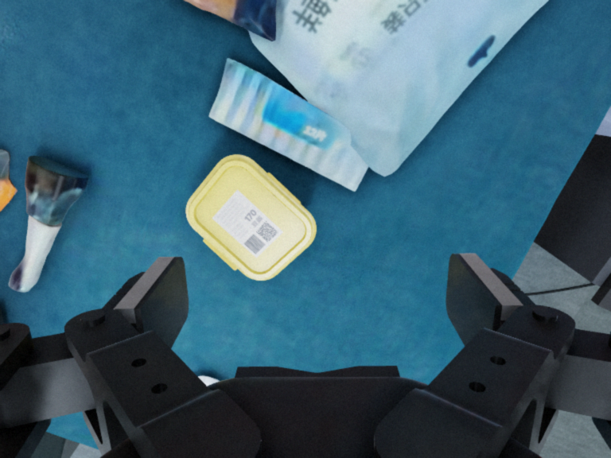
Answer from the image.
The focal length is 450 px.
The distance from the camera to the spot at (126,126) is 396 millimeters.
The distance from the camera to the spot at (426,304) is 437 millimeters.
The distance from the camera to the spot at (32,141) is 402 millimeters.
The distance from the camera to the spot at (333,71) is 363 millimeters.
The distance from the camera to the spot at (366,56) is 356 millimeters.
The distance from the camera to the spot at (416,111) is 366 millimeters.
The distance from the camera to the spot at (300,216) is 354 millimeters.
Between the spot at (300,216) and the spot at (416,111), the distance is 128 millimeters.
